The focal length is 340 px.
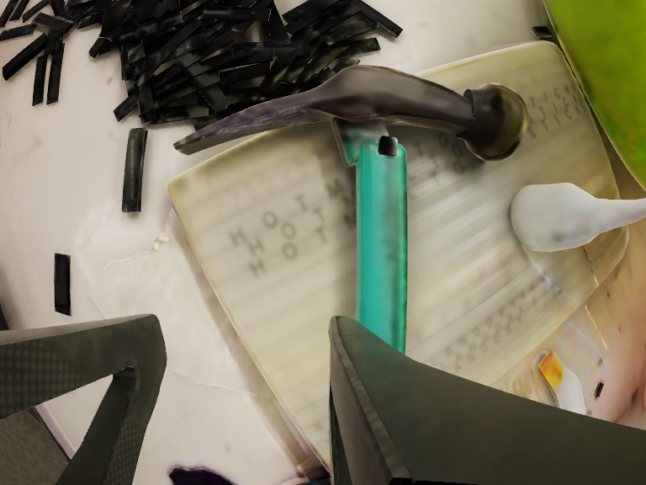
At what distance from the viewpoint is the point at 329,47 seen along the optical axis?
15.5 cm

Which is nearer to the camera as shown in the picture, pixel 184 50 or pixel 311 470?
pixel 184 50

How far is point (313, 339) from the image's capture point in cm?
13.7

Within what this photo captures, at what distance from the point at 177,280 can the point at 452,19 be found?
0.738 ft

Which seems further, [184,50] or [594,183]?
[594,183]

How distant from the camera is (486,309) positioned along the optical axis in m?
0.151

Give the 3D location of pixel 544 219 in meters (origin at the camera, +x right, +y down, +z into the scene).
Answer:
(0.100, -0.010, 0.129)

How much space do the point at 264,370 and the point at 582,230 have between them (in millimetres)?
152

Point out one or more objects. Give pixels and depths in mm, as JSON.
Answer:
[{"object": "small black strip", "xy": [60, 275], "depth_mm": 138}, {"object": "hammer", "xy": [505, 114], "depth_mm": 118}]

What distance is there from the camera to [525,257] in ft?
0.508

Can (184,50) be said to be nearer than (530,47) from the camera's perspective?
Yes

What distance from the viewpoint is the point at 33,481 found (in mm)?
698

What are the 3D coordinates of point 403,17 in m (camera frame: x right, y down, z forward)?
(0.049, -0.137, 0.168)

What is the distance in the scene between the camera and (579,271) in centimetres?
16.3

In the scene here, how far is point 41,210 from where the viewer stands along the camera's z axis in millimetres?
137

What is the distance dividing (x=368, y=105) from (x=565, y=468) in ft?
0.407

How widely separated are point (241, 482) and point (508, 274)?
0.188 metres

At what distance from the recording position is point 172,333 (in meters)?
0.150
